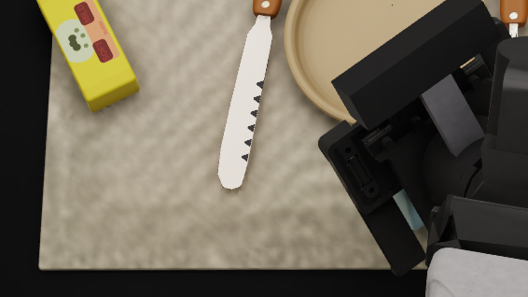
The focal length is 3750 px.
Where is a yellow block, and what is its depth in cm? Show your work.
Location: (78, 5)
Edges: (63, 55), (112, 30)
Size in pixels = sqrt((112 - 63)**2 + (55 - 30)**2) = 55 px
Actual size ~ 3.3 cm
Distance from the camera = focal length * actual size / size in pixels = 3750 * 3.3 / 55 = 225.0 cm
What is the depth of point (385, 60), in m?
2.026
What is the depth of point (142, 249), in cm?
223.7
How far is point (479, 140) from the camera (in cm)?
205.6
